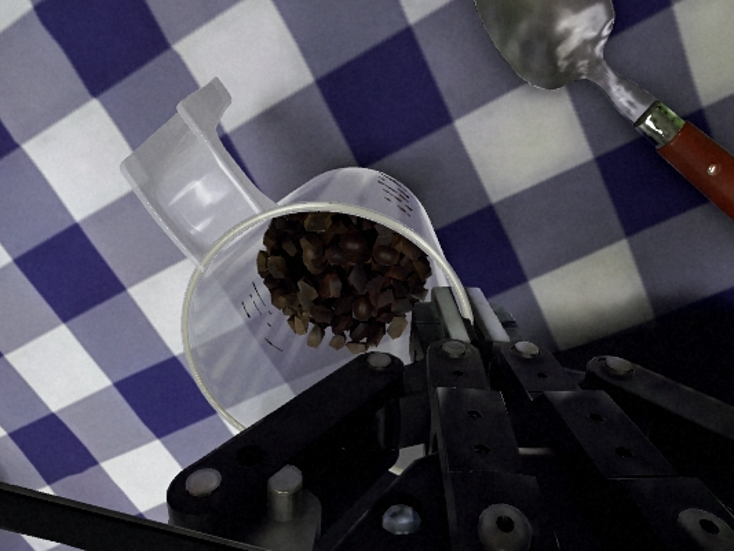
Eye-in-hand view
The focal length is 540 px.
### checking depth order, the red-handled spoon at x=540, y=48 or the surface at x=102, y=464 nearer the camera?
The red-handled spoon at x=540, y=48.

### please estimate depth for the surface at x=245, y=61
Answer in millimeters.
About 219 mm.

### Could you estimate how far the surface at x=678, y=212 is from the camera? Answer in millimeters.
About 234 mm.

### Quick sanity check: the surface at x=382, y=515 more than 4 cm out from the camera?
Yes.

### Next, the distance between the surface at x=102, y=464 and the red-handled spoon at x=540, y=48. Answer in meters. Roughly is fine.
About 0.31 m.

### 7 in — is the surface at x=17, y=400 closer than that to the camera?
No.

